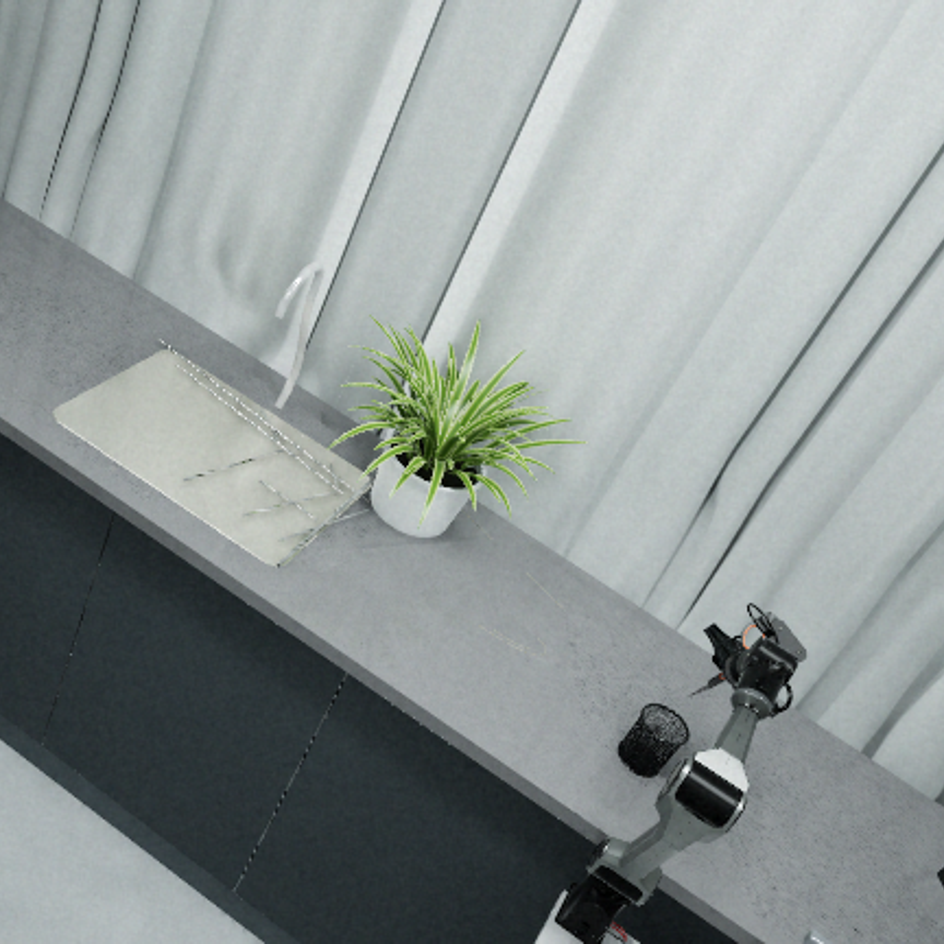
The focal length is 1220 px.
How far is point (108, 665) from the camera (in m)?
2.456
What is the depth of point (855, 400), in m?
2.183
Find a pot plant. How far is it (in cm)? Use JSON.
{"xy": [416, 484], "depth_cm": 233.6}
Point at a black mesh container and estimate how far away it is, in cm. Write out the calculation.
Position in the image: (634, 761)
Edges: (625, 766), (676, 712)
Size in the image = √((676 − 625)² + (766 − 712)²) = 74 px
Real size ≈ 13.0 cm
Distance = focal length × real size ÷ size in the image = 1220 × 13.0 ÷ 74 = 214.3 cm
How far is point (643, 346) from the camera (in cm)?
231.4
